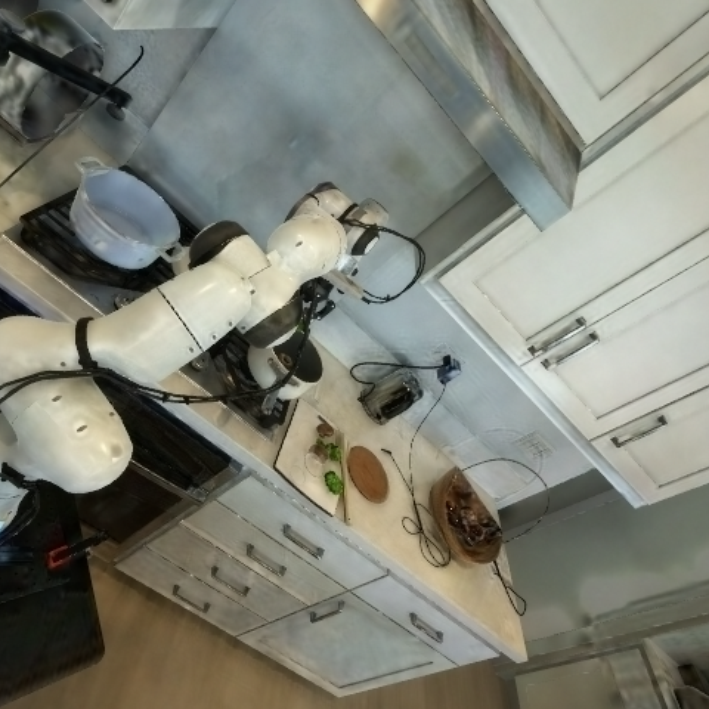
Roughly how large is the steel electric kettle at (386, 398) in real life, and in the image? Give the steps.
Physical span: about 20.3 cm
Endpoints: (368, 410), (418, 379)
Span in pixels = sqrt((418 - 368)^2 + (410 - 379)^2) = 59 px
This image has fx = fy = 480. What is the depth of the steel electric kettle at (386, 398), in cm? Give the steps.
Depth = focal length * physical span / span in pixels = 480 * 20.3 / 59 = 165.2 cm
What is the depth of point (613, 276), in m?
1.134
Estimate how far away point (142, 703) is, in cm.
154.8
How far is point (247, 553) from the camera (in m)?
1.396
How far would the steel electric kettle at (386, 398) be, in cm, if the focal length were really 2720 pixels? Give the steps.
Depth = focal length * physical span / span in pixels = 2720 * 20.3 / 59 = 935.9 cm
